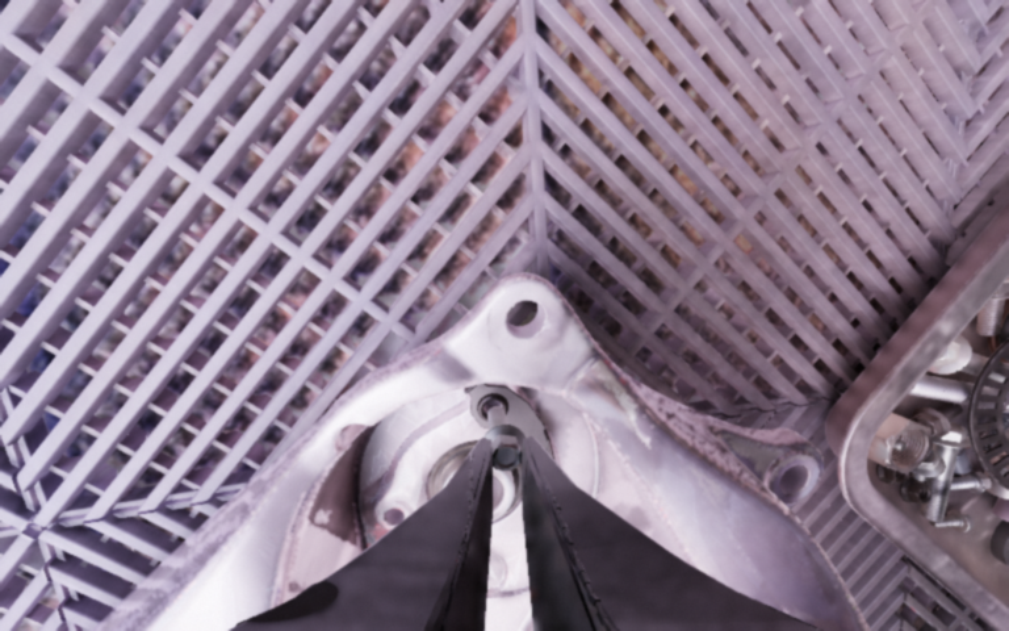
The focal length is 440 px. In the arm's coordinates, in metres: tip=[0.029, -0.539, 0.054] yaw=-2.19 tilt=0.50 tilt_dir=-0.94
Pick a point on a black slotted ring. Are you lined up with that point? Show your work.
Black slotted ring: pixel (1004, 388)
Spot straight below the gripper: (483, 373)
Error right in the image ≈ 0.240 m
Error up in the image ≈ -0.023 m
Image right, in the arm's axes = (cos(yaw), sin(yaw)) = (cos(-2.19), sin(-2.19)) = (-0.580, -0.814)
Image up, in the arm's axes = (-sin(yaw), cos(yaw)) = (0.814, -0.580)
Move = error right × image right + error up × image up = 0.240 × (-0.580, -0.814) + (-0.023) × (0.814, -0.580) = (-0.158, -0.182) m
Goal = tip + move = (0.029, -0.539) + (-0.158, -0.182) = (-0.129, -0.721) m
Length of the move = √((-0.158)² + (-0.182)²) = 0.241 m
Lined up (within 0.02 m)? 0.241 ≥ 0.02, so no
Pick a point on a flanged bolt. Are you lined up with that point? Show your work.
Flanged bolt: pixel (936, 421)
Spot straight below the gripper: (483, 373)
Error right in the image ≈ 0.215 m
Error up in the image ≈ -0.040 m
Image right, in the arm's axes = (cos(yaw), sin(yaw)) = (cos(-2.19), sin(-2.19)) = (-0.580, -0.814)
Image up, in the arm's axes = (-sin(yaw), cos(yaw)) = (0.814, -0.580)
Move = error right × image right + error up × image up = 0.215 × (-0.580, -0.814) + (-0.040) × (0.814, -0.580) = (-0.157, -0.152) m
Goal = tip + move = (0.029, -0.539) + (-0.157, -0.152) = (-0.128, -0.691) m
Length of the move = √((-0.157)² + (-0.152)²) = 0.219 m
Lined up (within 0.02 m)? 0.219 ≥ 0.02, so no
